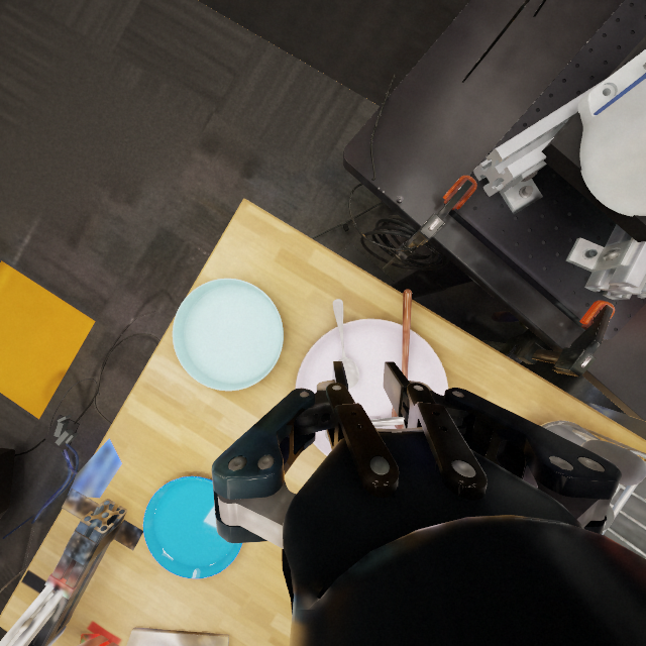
After a 10 cm push forward along its pointing axis, is the end effector still shy of the silver spoon at (350, 374)?
yes
After a 10 cm push forward along its pointing axis, is the end effector still shy of the light turquoise plate at (220, 333)?
yes
After a 10 cm push forward along its pointing axis, is the end effector still shy of the wooden spoon at (406, 317)?
yes
After a 20 cm push forward along its pointing axis, is the end effector still shy of the spot at (645, 455)?
no
